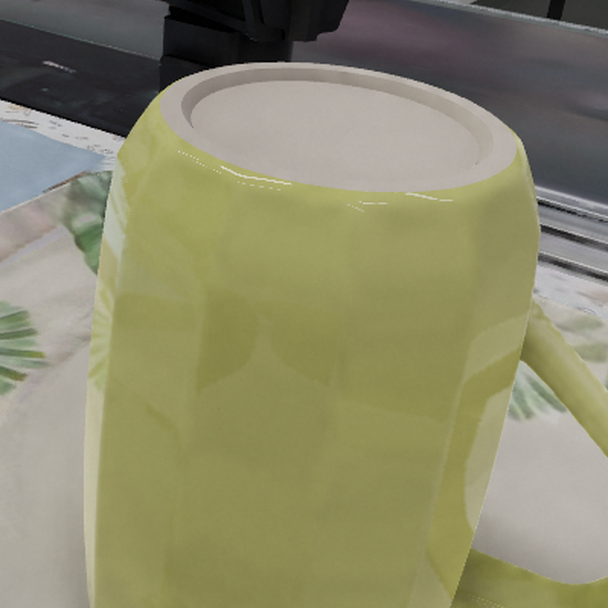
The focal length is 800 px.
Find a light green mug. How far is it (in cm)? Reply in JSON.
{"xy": [322, 447], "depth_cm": 11.7}
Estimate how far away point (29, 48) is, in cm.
55.7
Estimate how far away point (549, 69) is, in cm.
61.1
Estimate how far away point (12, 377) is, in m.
0.246
